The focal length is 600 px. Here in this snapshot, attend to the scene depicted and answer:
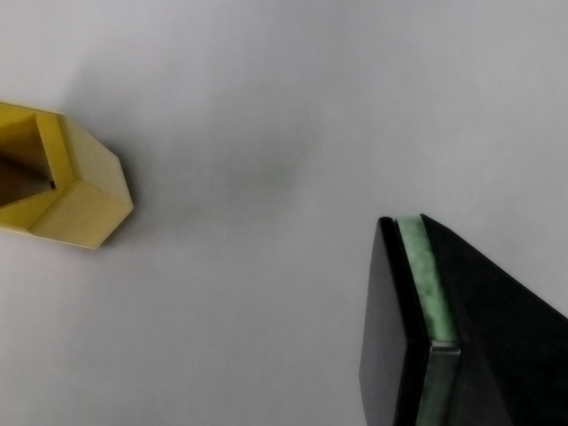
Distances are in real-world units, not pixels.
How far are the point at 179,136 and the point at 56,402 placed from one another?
8.0 cm

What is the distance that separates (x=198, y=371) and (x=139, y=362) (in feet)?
0.053

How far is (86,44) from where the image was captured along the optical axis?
0.174m

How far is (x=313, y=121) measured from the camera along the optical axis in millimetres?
171

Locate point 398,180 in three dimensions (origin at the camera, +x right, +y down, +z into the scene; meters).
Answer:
(0.032, -0.009, 0.170)

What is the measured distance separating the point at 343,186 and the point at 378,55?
3.9cm

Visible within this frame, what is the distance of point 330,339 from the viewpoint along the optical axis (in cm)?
16.4

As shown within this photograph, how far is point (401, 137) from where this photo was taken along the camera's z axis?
171mm

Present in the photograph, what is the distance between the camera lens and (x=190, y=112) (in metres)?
0.171

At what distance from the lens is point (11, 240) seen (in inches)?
6.55

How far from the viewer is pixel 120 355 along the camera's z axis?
0.163 meters

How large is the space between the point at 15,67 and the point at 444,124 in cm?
12.4

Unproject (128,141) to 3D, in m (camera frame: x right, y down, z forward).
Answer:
(-0.044, -0.020, 0.170)

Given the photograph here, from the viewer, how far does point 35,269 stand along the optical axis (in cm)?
16.5

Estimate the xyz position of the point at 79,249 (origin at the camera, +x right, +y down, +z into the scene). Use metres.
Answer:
(-0.057, 0.010, 0.166)

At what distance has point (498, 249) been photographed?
16.7 cm

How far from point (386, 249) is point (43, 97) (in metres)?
0.138

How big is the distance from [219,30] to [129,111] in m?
0.035
